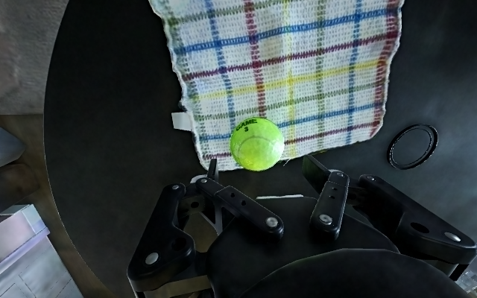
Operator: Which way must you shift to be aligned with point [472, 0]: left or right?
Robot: right
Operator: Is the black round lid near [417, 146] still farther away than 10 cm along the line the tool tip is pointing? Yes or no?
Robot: no
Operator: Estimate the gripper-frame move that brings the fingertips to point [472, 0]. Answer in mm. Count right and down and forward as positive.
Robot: 277, -176, 75
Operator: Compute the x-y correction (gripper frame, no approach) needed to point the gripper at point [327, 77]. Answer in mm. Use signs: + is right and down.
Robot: 105, -88
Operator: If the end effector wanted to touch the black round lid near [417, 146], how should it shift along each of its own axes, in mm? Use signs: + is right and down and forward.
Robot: 286, 18, 73
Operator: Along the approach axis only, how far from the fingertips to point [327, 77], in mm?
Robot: 72
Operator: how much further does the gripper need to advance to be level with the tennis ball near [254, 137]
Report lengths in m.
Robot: 0.010
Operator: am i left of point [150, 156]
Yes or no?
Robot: no
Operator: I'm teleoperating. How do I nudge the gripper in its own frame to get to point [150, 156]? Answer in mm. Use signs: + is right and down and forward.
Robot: -149, 24, 75
